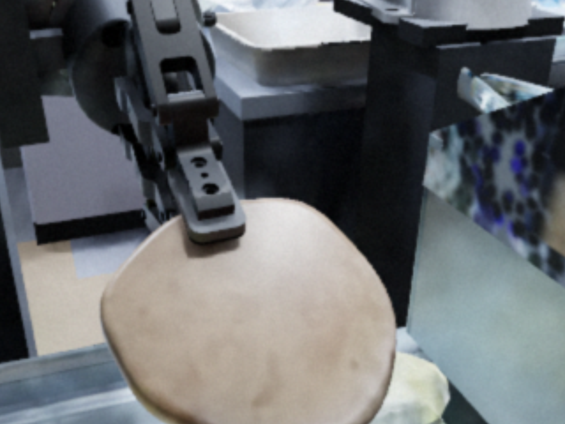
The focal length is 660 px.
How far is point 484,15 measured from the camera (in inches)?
25.89

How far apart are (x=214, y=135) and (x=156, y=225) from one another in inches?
2.68

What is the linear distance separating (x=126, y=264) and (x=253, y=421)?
7.2 cm

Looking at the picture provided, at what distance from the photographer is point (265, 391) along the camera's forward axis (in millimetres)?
219

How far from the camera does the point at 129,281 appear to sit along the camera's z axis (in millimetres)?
233

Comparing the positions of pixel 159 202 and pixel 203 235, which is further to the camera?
pixel 159 202

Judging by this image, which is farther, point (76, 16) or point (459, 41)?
point (459, 41)

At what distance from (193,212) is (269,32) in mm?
867

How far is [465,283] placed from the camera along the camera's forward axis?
1.263 feet

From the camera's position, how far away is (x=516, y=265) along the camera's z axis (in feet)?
1.12

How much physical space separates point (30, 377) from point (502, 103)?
0.33 m

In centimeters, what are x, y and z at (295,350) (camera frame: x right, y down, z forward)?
(0.4, 4.8, 22.8)

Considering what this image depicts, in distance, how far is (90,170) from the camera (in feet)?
6.38

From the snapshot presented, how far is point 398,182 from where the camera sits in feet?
2.51

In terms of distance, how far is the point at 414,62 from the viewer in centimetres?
69.6

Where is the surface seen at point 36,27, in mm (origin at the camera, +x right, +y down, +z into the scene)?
(-131, -98, 349)

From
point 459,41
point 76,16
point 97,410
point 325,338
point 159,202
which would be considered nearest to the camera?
point 325,338

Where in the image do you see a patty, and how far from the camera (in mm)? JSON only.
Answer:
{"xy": [263, 331], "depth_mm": 230}
